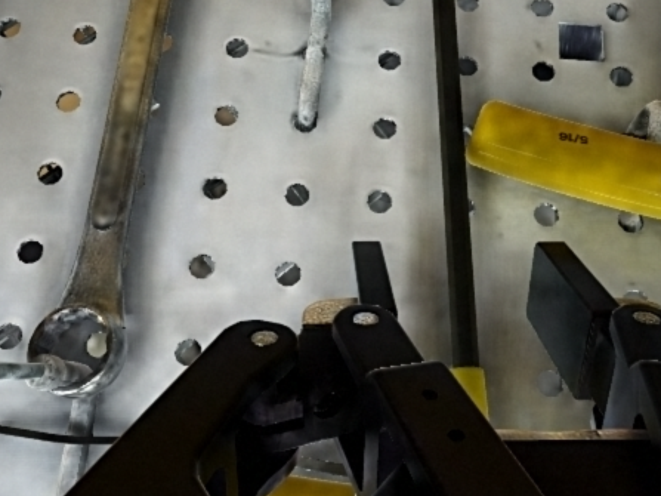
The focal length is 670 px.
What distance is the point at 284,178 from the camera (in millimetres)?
206

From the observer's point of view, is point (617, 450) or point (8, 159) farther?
point (8, 159)

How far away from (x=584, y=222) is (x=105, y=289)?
5.51 inches

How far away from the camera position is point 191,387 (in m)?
0.102

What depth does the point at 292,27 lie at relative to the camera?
224mm

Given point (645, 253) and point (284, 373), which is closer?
point (284, 373)

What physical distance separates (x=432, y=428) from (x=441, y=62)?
134 mm

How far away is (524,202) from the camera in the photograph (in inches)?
8.02

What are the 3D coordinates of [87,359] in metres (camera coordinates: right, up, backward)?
(-0.068, -0.031, -0.187)

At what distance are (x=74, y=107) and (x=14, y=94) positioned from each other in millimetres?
527

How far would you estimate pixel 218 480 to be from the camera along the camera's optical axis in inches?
3.93

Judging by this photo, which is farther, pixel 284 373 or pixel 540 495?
pixel 284 373

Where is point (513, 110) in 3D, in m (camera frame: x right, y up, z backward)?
(0.051, 0.039, -0.188)

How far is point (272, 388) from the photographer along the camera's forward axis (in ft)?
0.381

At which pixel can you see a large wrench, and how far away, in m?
(105, 255), 0.185 m

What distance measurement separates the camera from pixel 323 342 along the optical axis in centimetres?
12.6

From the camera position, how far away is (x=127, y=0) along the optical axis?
0.227 metres

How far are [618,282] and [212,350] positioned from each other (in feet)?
0.438
